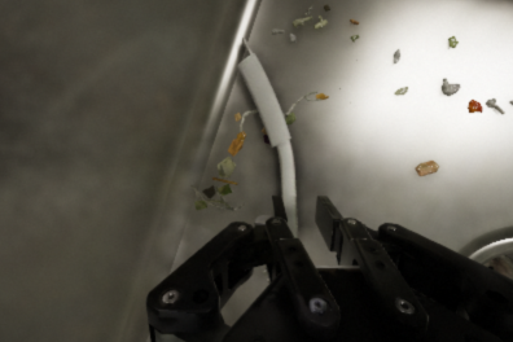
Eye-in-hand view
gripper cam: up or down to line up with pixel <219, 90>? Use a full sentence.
To point right at pixel <219, 90>, the image-frame shift for the gripper is up.

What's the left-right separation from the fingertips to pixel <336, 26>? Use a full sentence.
Laterally, pixel <336, 26> lies away from the gripper tips by 1.4 in to the right.

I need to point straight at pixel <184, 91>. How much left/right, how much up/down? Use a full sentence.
Getting the TCP in line with pixel <184, 91> takes 3.3 in to the left and 3.3 in up.

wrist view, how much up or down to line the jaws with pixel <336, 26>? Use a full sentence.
Relative to where the jaws point in the wrist view, pixel <336, 26> is 5.4 in up.

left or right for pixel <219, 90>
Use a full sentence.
In the photo, pixel <219, 90> is found to the left of the gripper.

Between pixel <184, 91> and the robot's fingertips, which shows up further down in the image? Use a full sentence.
The robot's fingertips are further down in the image.

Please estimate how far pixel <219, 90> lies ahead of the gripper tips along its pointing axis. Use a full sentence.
The approach depth from the fingertips to pixel <219, 90> is about 2.5 in.

